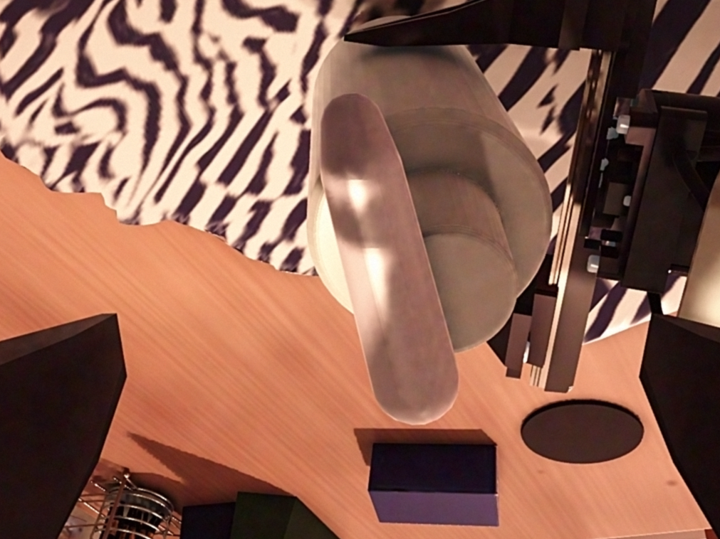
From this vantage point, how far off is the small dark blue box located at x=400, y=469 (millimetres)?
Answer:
From where the picture was taken, the small dark blue box located at x=400, y=469 is about 643 millimetres away.
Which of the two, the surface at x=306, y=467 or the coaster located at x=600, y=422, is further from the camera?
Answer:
Of the surface at x=306, y=467 and the coaster located at x=600, y=422, the more remote from the camera is the surface at x=306, y=467.
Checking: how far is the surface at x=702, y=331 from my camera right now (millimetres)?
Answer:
The camera is separated from the surface at x=702, y=331 by 91 millimetres.
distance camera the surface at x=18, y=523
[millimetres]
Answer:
The estimated depth of the surface at x=18, y=523 from the camera is 80 millimetres.
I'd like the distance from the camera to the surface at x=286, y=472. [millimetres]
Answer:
Seen from the camera, the surface at x=286, y=472 lies at a depth of 726 millimetres.
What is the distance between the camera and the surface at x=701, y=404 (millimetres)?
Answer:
From where the picture was taken, the surface at x=701, y=404 is about 89 millimetres away.
